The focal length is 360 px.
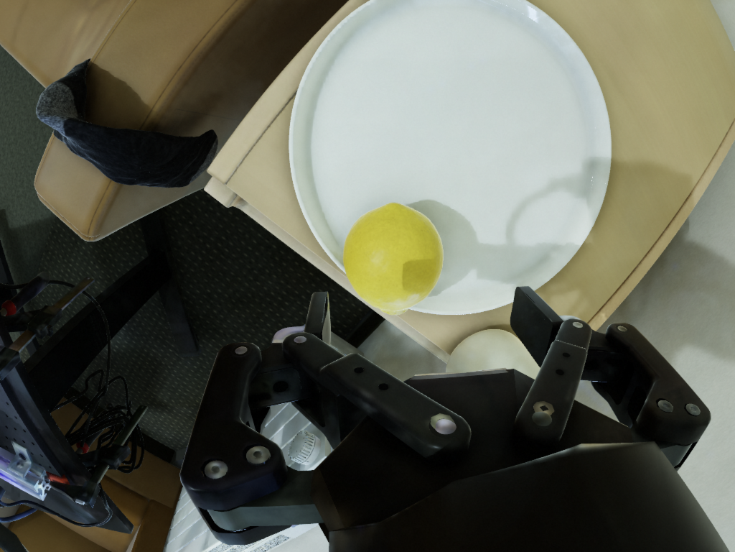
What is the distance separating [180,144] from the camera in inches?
11.75

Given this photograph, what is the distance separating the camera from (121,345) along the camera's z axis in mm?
1097

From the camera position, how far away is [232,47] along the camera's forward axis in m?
0.284

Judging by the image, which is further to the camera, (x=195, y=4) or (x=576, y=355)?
(x=195, y=4)

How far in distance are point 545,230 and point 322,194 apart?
19.0cm

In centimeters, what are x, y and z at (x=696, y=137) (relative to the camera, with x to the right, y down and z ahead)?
(37.0, -15.5, 26.6)

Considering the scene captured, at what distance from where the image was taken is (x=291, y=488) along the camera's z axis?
0.070m

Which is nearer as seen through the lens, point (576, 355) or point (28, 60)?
point (576, 355)

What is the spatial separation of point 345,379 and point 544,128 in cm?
26.4

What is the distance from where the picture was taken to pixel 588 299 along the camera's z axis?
328mm

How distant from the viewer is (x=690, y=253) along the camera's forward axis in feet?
1.184

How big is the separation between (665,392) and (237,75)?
0.452 metres

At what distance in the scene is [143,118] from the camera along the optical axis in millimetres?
256

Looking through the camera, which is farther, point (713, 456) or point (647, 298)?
point (647, 298)

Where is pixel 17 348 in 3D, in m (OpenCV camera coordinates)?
(-0.433, 0.090, 0.292)

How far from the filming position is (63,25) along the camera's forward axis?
1.162 ft

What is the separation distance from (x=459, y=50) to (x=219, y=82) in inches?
9.88

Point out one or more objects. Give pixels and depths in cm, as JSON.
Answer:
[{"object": "sock", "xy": [60, 102], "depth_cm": 18.9}, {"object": "yellow lemon", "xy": [387, 241], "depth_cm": 21.4}, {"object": "black cord", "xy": [95, 524], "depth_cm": 39.9}]
